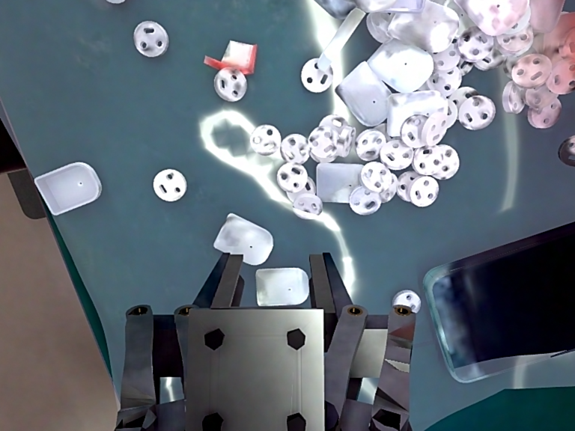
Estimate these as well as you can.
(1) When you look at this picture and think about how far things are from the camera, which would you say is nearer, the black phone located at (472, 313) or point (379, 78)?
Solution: Point (379, 78), it seems.
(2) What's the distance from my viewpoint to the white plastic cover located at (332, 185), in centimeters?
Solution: I'd say 21.6 centimeters.
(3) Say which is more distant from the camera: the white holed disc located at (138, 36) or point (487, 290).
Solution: Point (487, 290), I'd say.
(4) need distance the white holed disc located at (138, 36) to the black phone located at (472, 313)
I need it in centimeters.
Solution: Estimated: 25.2 centimeters.
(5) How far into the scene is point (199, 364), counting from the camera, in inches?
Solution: The depth is 2.9 inches.
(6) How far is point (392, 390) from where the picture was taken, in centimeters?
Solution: It's roughly 10.8 centimeters from the lens.
